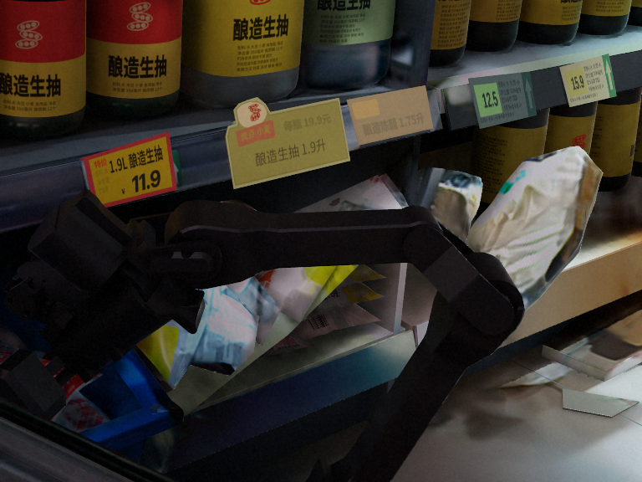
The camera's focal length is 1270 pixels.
Can you tell how much farther the camera is from the point at <146, 80> than from the point at <272, 253>?
(A) 0.19 metres
(B) 0.38 metres
(C) 0.09 metres
(D) 0.05 metres
(A) 0.19 metres

Of the two, the point at <493, 263> and the point at <262, 323>, which one is farther back?
(A) the point at <493, 263>
(B) the point at <262, 323>
(B) the point at <262, 323>

Checking: how far is the point at <75, 41> from my camera right now?
(A) 0.57 metres
(B) 2.34 metres
(C) 1.16 metres
(D) 4.72 metres
(C) 1.16 metres

At what distance from the camera does the point at <307, 317> appear?
(A) 0.76 metres
(B) 1.43 metres
(B) 1.43 metres

quick q: the point at <542, 76> under 4 metres from the cam?
(A) No
(B) Yes
(B) Yes

If you measured straight from the point at <262, 323> to the point at <272, 253> with a ruler, what would you get?
(A) 1.10 metres
(B) 0.26 metres
(C) 0.53 metres
(D) 0.13 metres
(B) 0.26 metres

